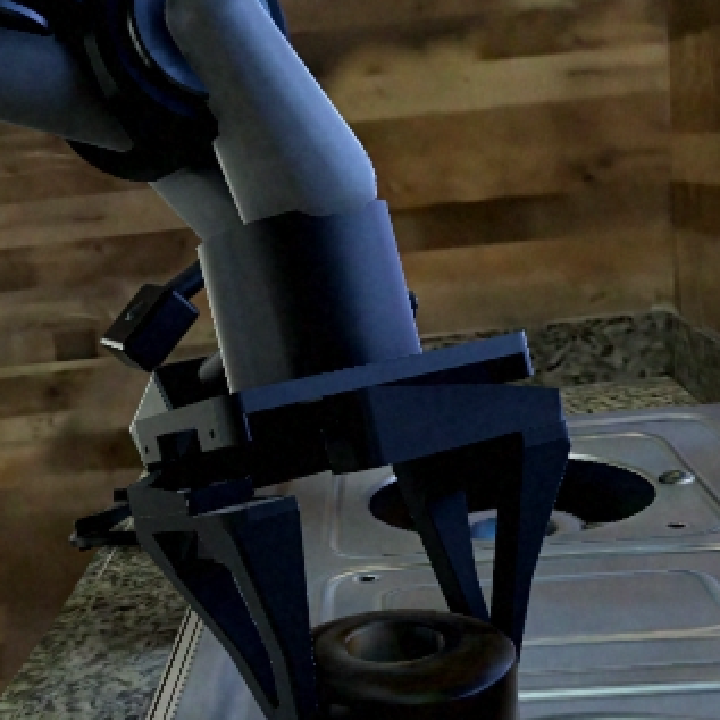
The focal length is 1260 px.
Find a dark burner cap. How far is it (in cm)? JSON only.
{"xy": [459, 671], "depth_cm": 34.1}
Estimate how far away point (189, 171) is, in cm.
36.4
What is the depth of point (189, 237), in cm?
150.4
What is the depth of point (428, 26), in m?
1.426
